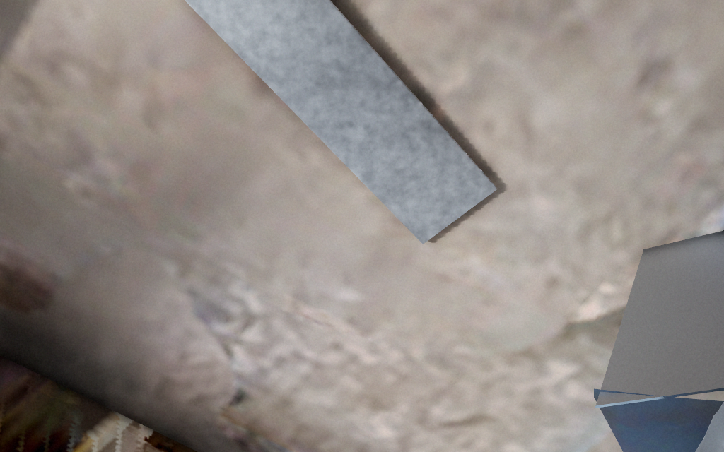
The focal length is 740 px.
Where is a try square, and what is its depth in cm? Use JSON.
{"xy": [346, 85], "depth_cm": 18.0}
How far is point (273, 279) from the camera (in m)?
0.209
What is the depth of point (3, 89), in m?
0.186
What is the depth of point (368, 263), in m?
0.206
